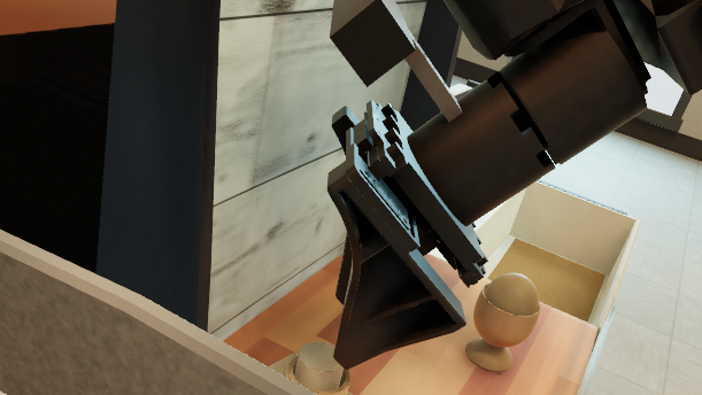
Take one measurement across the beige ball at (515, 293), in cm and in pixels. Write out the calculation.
Physical size ≈ 3.9 cm
Endpoints: (491, 282), (538, 305)
Apparent size = √((538 − 491)² + (305 − 282)²) = 52 px
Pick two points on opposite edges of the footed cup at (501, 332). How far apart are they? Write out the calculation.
Physical size ≈ 4.1 cm
Endpoints: (473, 320), (522, 341)
Apparent size = √((522 − 473)² + (341 − 320)²) = 53 px
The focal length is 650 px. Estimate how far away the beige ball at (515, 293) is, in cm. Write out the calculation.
Depth = focal length × physical size ÷ apparent size = 650 × 3.9 ÷ 52 = 48.8 cm
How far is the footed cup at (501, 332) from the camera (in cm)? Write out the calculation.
Depth = focal length × physical size ÷ apparent size = 650 × 4.1 ÷ 53 = 50.3 cm
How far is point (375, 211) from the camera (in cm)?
29.4
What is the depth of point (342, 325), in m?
0.350
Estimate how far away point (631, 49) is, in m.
0.311
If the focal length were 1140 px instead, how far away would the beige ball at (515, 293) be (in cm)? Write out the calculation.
Depth = focal length × physical size ÷ apparent size = 1140 × 3.9 ÷ 52 = 85.5 cm
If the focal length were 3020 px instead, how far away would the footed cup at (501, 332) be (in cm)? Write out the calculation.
Depth = focal length × physical size ÷ apparent size = 3020 × 4.1 ÷ 53 = 233.6 cm
